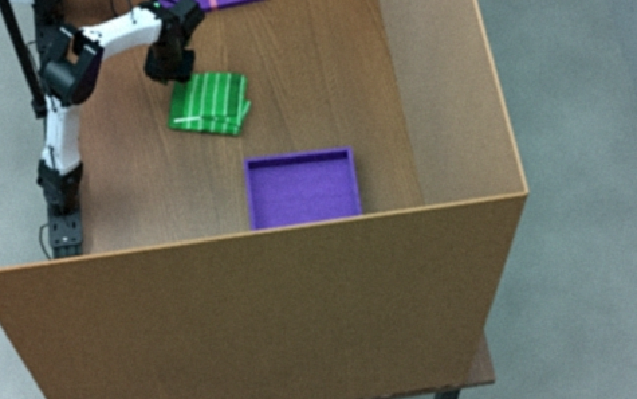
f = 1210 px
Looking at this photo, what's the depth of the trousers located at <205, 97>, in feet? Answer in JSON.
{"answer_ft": 8.9}
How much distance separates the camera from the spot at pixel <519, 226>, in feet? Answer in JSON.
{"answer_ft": 11.2}
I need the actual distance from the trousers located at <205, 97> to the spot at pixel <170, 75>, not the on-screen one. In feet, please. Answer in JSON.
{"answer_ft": 0.4}
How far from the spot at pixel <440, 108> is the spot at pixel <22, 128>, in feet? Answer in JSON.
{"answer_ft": 5.6}
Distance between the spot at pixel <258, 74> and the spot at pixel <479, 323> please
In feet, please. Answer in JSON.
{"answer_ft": 3.0}
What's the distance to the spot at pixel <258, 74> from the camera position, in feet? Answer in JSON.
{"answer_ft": 9.1}
